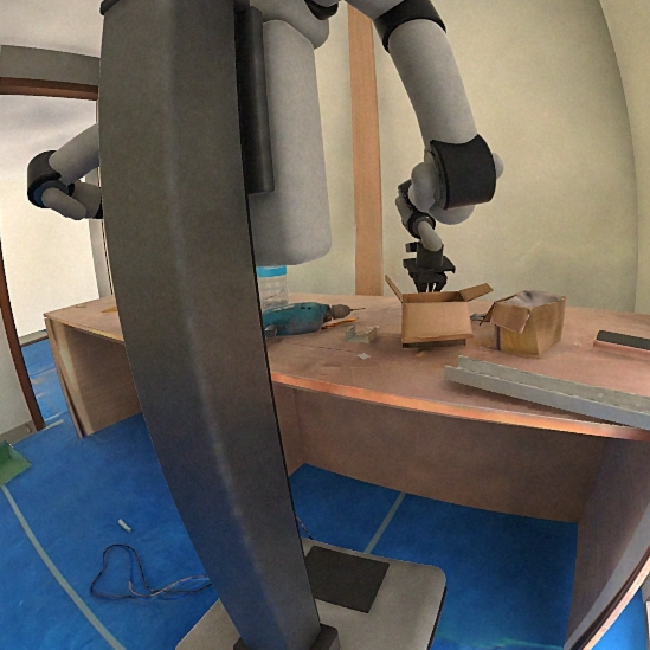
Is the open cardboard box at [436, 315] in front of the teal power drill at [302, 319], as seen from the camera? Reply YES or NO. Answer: YES.
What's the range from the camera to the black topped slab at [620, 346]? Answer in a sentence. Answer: It's about 509 mm away.
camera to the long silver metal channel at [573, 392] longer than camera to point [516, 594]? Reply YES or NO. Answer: NO.
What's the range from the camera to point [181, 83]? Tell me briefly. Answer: 237 mm.
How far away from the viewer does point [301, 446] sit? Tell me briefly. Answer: Roughly 1458 mm from the viewpoint.
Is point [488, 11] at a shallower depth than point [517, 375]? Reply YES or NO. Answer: NO.
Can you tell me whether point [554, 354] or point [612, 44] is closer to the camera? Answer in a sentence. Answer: Point [554, 354] is nearer.
